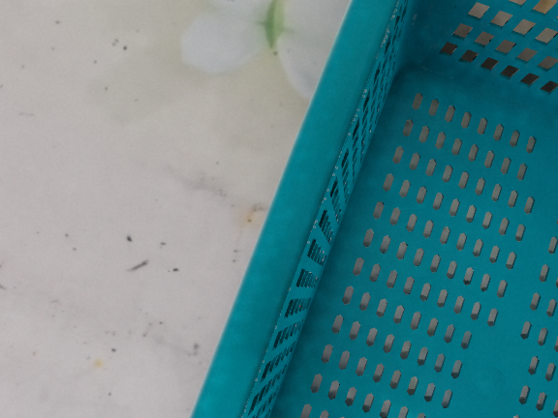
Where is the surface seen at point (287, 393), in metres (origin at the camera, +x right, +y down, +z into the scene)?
(0.004, 0.089, 0.235)

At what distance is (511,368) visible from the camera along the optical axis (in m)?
0.242

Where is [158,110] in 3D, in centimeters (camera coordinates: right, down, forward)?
(-6.1, -5.0, 24.7)

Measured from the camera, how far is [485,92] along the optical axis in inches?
9.93

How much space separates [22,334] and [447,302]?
20.8cm

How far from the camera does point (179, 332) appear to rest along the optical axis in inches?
9.39

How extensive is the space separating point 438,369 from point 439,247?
0.199 feet

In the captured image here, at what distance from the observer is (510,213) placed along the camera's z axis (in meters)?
0.249

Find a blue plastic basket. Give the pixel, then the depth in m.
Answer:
(284, 290), 0.137 m

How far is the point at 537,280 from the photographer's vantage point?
247 millimetres

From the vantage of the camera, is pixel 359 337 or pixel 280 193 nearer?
pixel 280 193

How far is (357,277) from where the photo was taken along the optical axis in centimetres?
24.2

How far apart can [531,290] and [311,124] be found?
170 mm

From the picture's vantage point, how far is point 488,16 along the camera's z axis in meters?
0.212

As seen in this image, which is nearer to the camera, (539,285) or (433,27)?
(433,27)

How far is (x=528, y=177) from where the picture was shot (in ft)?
0.824

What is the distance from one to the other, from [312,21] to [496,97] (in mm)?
103

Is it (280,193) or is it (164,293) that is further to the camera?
(164,293)
